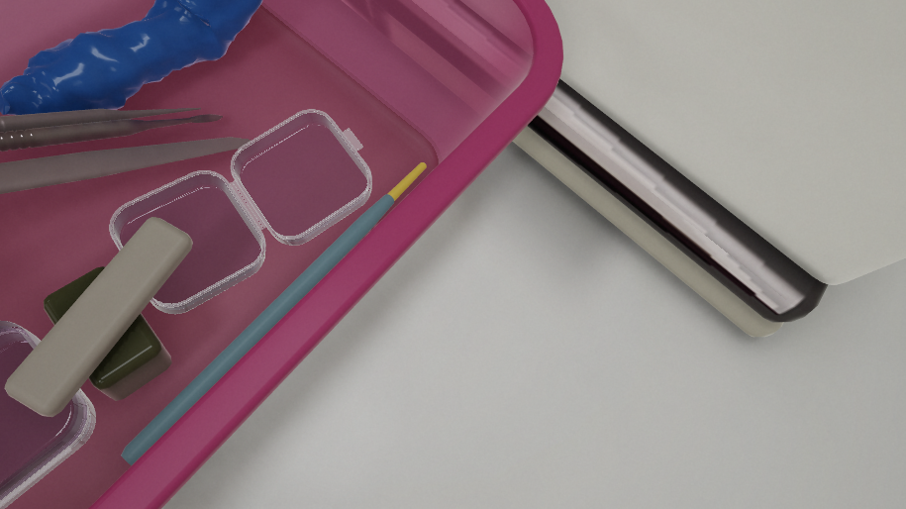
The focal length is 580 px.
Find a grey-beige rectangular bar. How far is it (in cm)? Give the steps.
Pixel: (80, 329)
Edges: (78, 298), (122, 334)
Apparent size = sqrt((122 - 78)^2 + (334 - 298)^2) = 57 px
Physical size ≈ 1.3 cm
Distance from the camera = focal length * physical size / apparent size = 580 * 1.3 / 57 = 13.2 cm
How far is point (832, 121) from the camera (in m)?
0.14
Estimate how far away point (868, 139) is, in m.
0.14
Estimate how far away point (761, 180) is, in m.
0.16
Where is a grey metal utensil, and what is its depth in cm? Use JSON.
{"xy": [37, 176], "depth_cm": 14.0}
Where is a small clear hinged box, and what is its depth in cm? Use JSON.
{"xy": [274, 170], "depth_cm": 18.2}
